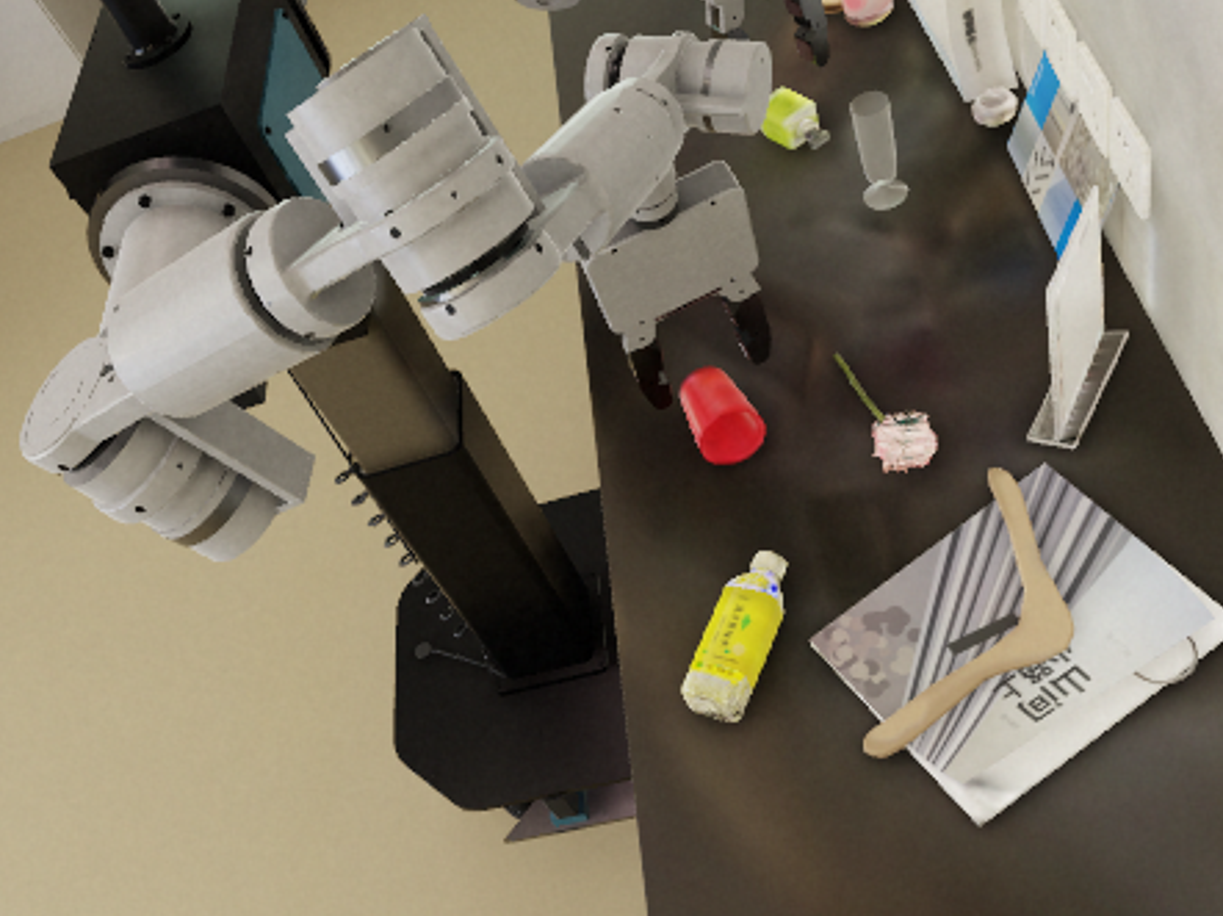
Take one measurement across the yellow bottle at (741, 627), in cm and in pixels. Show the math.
Physical span ≈ 15.6 cm
Edges: (705, 716), (766, 570)
Span in the image = √((766 − 705)² + (716 − 570)²) = 158 px
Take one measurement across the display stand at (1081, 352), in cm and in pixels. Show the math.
Physical span ≈ 21.6 cm
Edges: (1069, 447), (1098, 227)
Span in the image = √((1098 − 1069)² + (447 − 227)²) = 222 px
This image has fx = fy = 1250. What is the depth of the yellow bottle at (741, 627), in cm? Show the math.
Distance = focal length × physical span / span in the image = 1250 × 15.6 / 158 = 123.4 cm
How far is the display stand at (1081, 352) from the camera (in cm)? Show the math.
Distance = focal length × physical span / span in the image = 1250 × 21.6 / 222 = 121.6 cm
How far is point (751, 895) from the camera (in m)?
1.09
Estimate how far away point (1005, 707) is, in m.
1.09
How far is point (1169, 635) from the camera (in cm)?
107.6
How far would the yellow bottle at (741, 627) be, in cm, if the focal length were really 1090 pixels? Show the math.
Distance = focal length × physical span / span in the image = 1090 × 15.6 / 158 = 107.6 cm
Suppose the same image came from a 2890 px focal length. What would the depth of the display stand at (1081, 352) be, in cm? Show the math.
Distance = focal length × physical span / span in the image = 2890 × 21.6 / 222 = 281.2 cm
